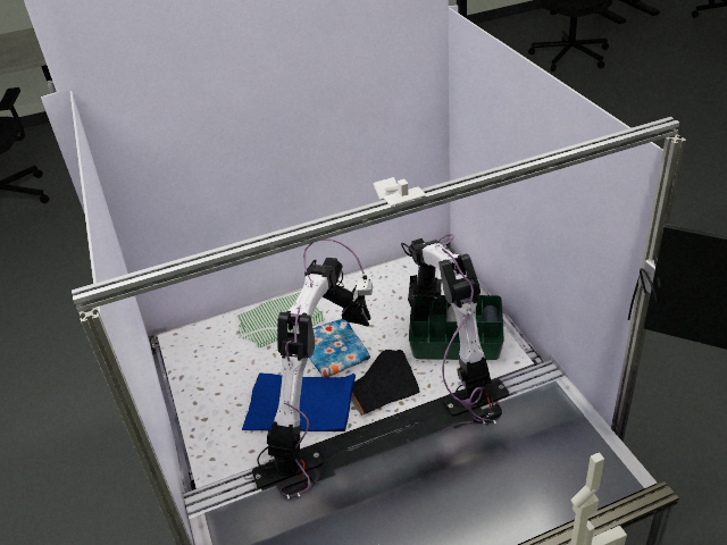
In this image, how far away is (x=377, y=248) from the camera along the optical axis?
9.507 ft

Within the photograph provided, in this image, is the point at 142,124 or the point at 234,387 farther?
the point at 234,387

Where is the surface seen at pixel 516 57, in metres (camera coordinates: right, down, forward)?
(0.430, -0.606, 2.122)

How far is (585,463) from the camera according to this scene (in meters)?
2.118

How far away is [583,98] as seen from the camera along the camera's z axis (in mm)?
1875

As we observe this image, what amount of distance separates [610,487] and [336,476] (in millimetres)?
757

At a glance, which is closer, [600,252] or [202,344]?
[600,252]

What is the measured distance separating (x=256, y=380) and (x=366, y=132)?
91.2cm

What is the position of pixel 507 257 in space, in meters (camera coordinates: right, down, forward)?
(0.486, -0.052, 2.549)

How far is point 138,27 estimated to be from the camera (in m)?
2.121

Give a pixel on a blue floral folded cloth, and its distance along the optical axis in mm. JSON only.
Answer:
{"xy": [333, 353], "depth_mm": 2522}

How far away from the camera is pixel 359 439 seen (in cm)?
225.2

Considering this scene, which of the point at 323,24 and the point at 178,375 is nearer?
the point at 323,24

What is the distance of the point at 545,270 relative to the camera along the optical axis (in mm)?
2317

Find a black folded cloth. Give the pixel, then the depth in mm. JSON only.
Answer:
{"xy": [387, 383], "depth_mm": 2416}

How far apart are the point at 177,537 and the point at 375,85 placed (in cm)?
151.6

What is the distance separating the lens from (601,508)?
2020 mm

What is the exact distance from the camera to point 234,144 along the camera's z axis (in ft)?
7.968

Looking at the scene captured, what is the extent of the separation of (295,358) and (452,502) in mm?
583
